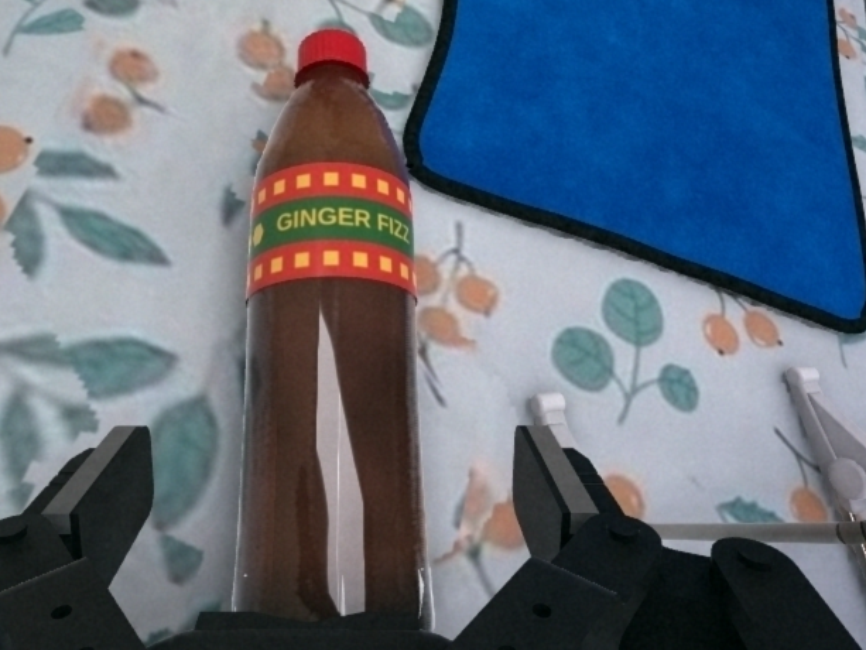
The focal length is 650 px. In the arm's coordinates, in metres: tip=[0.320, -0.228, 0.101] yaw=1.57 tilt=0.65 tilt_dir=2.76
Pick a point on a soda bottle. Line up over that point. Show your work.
Soda bottle: at (318, 527)
Going straight down, the gripper lands at: (302, 464)
Gap right in the picture ~ 0.005 m
Gap up in the picture ~ -0.017 m
Picture right, in the arm's axes = (cos(yaw), sin(yaw)) = (cos(1.57), sin(1.57)) = (0.001, 1.000)
Picture up, in the arm's axes = (-sin(yaw), cos(yaw)) = (-1.000, 0.001)
Move = gap right * picture right + gap up * picture up = 0.005 * (0.001, 1.000) + (-0.017) * (-1.000, 0.001) = (0.017, 0.005) m
Target = tip + move = (0.320, -0.228) + (0.017, 0.005) = (0.337, -0.223) m
Distance to move = sqrt(0.017**2 + 0.005**2) = 0.018 m
Lined up to begin with (within 0.02 m)? 0.018 < 0.02, so yes
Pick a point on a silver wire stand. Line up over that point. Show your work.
Silver wire stand: at (841, 438)
Going straight down, the gripper lands at: (302, 464)
Gap right in the picture ~ 0.264 m
Gap up in the picture ~ 0.022 m
Picture right, in the arm's axes = (cos(yaw), sin(yaw)) = (cos(1.57), sin(1.57)) = (0.001, 1.000)
Picture up, in the arm's axes = (-sin(yaw), cos(yaw)) = (-1.000, 0.001)
Move = gap right * picture right + gap up * picture up = 0.264 * (0.001, 1.000) + 0.022 * (-1.000, 0.001) = (-0.022, 0.264) m
Target = tip + move = (0.320, -0.228) + (-0.022, 0.264) = (0.298, 0.036) m
Distance to move = sqrt((-0.022)**2 + 0.264**2) = 0.265 m
Lined up to begin with (within 0.02 m)? 0.265 >= 0.02, so no
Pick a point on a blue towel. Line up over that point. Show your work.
Blue towel: at (564, 115)
Going straight down, the gripper lands at: (302, 464)
Gap right in the picture ~ 0.146 m
Gap up in the picture ~ 0.190 m
Picture right, in the arm's axes = (cos(yaw), sin(yaw)) = (cos(1.57), sin(1.57)) = (0.001, 1.000)
Picture up, in the arm's axes = (-sin(yaw), cos(yaw)) = (-1.000, 0.001)
Move = gap right * picture right + gap up * picture up = 0.146 * (0.001, 1.000) + 0.190 * (-1.000, 0.001) = (-0.190, 0.146) m
Target = tip + move = (0.320, -0.228) + (-0.190, 0.146) = (0.130, -0.082) m
Distance to move = sqrt((-0.190)**2 + 0.146**2) = 0.240 m
Lined up to begin with (within 0.02 m)? 0.240 >= 0.02, so no
